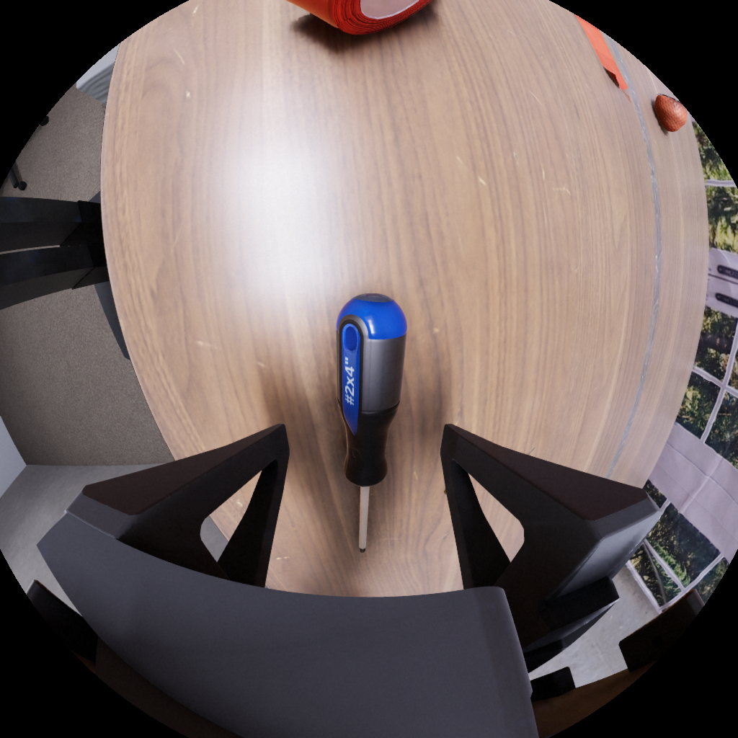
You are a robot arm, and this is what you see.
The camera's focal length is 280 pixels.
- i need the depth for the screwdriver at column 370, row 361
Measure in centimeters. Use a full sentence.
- Seen from the camera, the screwdriver at column 370, row 361 lies at a depth of 12.2 cm.
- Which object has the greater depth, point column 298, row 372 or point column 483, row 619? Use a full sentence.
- For point column 298, row 372 versus point column 483, row 619, the deeper object is point column 298, row 372.
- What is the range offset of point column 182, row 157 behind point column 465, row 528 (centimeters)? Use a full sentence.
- The distance from the camera to point column 182, row 157 exceeds that to point column 465, row 528 by 2.2 cm.
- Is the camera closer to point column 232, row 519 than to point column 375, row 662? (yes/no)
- no
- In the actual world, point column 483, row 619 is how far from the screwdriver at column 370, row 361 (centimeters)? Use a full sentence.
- Between point column 483, row 619 and the screwdriver at column 370, row 361, the distance is 10.8 cm.
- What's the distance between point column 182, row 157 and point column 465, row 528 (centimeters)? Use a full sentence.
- The actual distance between point column 182, row 157 and point column 465, row 528 is close to 20.8 cm.
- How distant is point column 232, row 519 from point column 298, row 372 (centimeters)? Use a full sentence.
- Going straight from point column 298, row 372 to point column 232, row 519 covers 14.6 cm.
